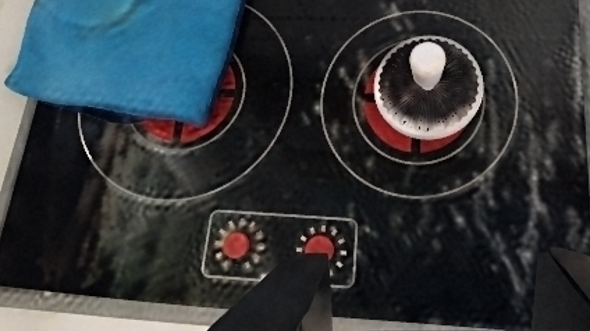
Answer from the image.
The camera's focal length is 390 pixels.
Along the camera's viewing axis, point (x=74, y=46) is 22.2 cm out.
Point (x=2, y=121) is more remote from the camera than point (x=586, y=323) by 18.0 cm.
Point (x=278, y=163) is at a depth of 18.4 cm.
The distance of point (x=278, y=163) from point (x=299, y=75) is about 4.4 cm.
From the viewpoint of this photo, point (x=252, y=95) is 19.6 cm away.
